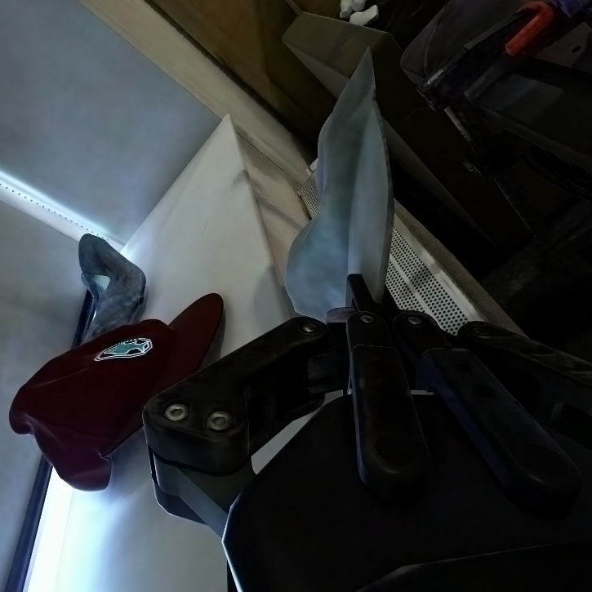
In end-effector coordinates, the vertical delta from the gripper's pointing axis to the red cap seen at x=100, y=398 is 170 millimeters down.
Along the tool axis, the red cap seen at x=100, y=398 sits beyond the tool tip by 133 millimeters.
